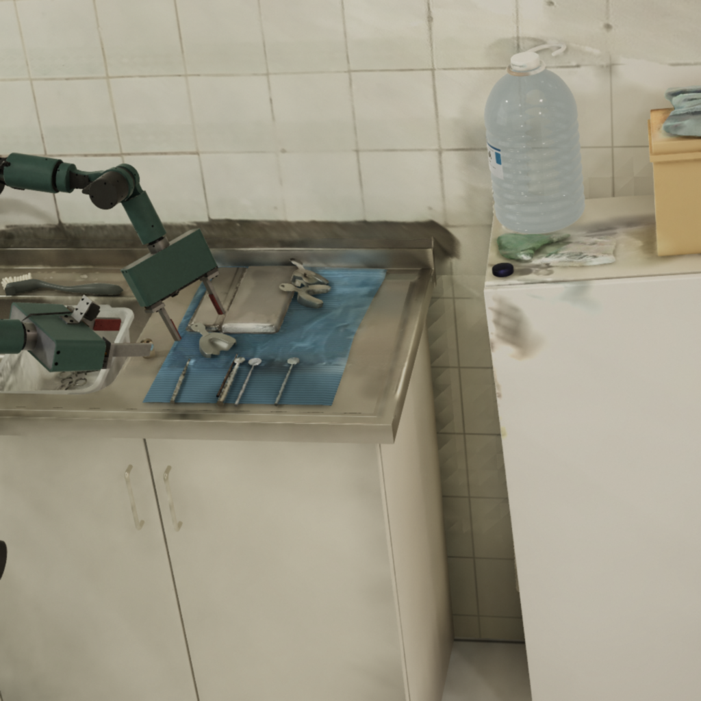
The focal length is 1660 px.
Where along the depth axis is the green cloth located at column 508, row 246, counting from the camera?
=> Roughly 2.85 m.
Work out how far the water jug located at column 543, row 152 is from the camera's viewpoint.
=> Close to 2.79 m.
How far back from the lens is the crinkled packet located at column 596, row 246?
=> Depth: 2.81 m.
Determine whether the impression tray located at column 213, row 341 is located at a distance greater than 2 m from the camera. Answer yes or no.
=> yes
